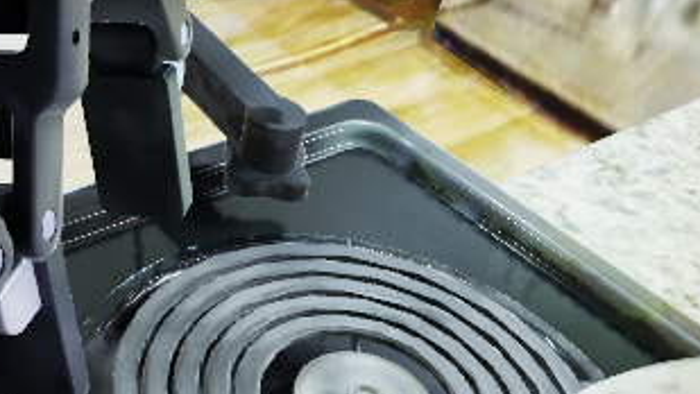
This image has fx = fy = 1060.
[request] Quick sanity check: the point at <12, 107> more than 7 centimetres out from the camera? Write 1 for yes and 0 for no.
[reply] 1
[request] Estimate how far from the lens the point at <499, 367> is. Answer in cm.
[reply] 43.6 centimetres.
[request] What distance separates the point at <12, 107> from the point at <248, 277>? Answer in cm.
[reply] Approximately 29.4 centimetres.
